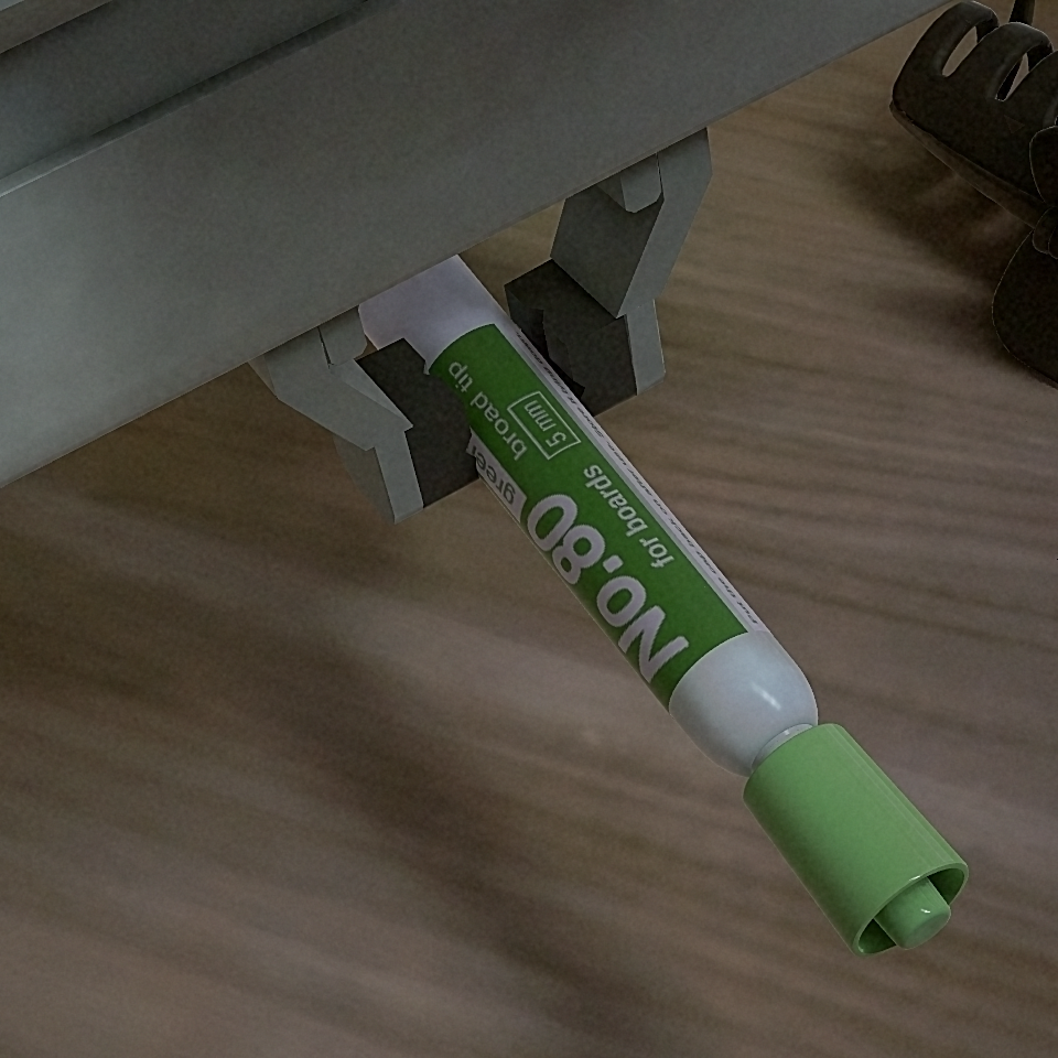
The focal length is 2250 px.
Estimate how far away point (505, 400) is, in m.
0.31
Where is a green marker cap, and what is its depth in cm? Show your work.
Location: (885, 900)
Edges: (784, 742), (931, 937)
Span in the image = √((931 − 784)² + (937 − 742)²) = 244 px
True span ≈ 2.9 cm
Depth = focal length × true span ÷ span in the image = 2250 × 2.9 ÷ 244 = 26.7 cm
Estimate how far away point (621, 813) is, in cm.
34.9
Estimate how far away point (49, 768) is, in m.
0.37
